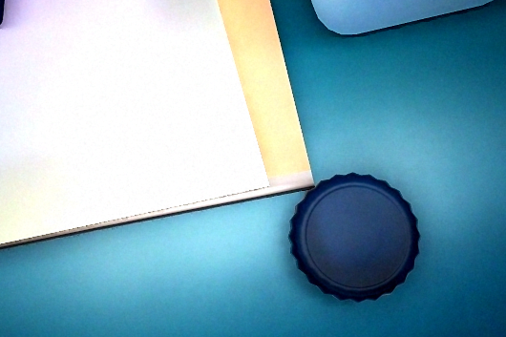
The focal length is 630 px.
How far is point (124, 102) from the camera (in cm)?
17.1
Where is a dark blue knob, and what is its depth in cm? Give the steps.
Pixel: (375, 228)
Opposite edges: (315, 186), (394, 289)
Size in the image = √((394 - 315)² + (289 - 186)²) = 130 px
Actual size ≈ 3.1 cm
Depth = focal length × actual size / size in the image = 630 × 3.1 / 130 = 15.0 cm
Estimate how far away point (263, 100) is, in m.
0.173
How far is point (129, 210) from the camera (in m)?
0.166
